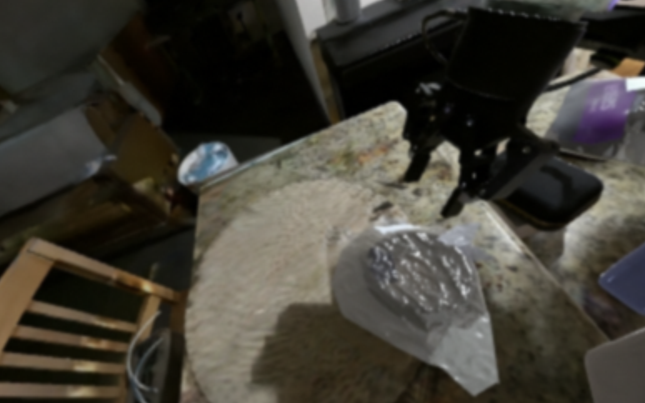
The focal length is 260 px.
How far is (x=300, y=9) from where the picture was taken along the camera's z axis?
1.408m

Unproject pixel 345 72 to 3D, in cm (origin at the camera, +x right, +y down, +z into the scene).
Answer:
(9.7, -61.2, 127.7)

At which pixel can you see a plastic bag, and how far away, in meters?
(437, 320), 0.290 meters

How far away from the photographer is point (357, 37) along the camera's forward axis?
133.4cm

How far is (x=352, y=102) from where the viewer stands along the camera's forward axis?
5.955 feet

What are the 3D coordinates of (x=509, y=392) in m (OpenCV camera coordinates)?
(0.178, 0.186, 0.268)

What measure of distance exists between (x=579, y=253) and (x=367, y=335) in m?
0.363

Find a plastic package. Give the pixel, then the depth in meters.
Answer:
[610,124], 0.492 meters

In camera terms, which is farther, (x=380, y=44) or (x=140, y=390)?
(x=380, y=44)

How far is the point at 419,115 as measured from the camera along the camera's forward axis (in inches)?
11.86

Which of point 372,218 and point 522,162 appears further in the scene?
point 372,218

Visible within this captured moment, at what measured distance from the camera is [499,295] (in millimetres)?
321

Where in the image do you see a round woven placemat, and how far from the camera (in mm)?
[335,383], 298 mm

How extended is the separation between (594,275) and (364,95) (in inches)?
63.58

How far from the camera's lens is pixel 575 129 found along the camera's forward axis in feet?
1.710

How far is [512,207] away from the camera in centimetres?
42.6

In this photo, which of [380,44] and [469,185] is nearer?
[469,185]

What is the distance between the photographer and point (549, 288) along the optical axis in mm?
314

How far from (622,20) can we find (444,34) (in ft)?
4.251

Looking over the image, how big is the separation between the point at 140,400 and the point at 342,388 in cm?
48.5
